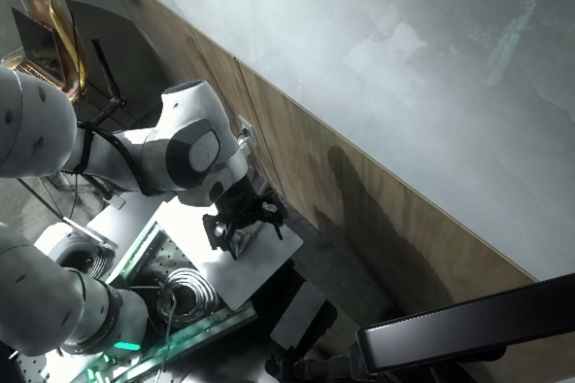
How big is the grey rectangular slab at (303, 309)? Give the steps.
Actual size ~ 12.9 cm
Opposite edges: (280, 345), (317, 288)
Size in pixels = sqrt((317 - 280)**2 + (345 - 288)**2) = 68 px
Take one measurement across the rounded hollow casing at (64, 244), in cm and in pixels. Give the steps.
Actual size ~ 11.9 cm
Opposite edges: (45, 230), (85, 260)
Size in pixels = sqrt((85 - 45)**2 + (260 - 230)**2) = 50 px
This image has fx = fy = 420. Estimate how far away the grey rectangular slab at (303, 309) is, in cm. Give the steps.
Distance = focal length * actual size / size in pixels = 420 * 12.9 / 68 = 79.7 cm
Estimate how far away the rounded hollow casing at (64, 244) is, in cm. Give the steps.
Distance = focal length * actual size / size in pixels = 420 * 11.9 / 50 = 100.0 cm
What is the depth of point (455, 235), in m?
0.776
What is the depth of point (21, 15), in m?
1.441
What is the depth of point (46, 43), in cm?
139.6
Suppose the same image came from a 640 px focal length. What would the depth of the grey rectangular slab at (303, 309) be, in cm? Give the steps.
Distance = focal length * actual size / size in pixels = 640 * 12.9 / 68 = 121.4 cm
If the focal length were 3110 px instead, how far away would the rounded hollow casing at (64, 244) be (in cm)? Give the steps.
Distance = focal length * actual size / size in pixels = 3110 * 11.9 / 50 = 740.2 cm
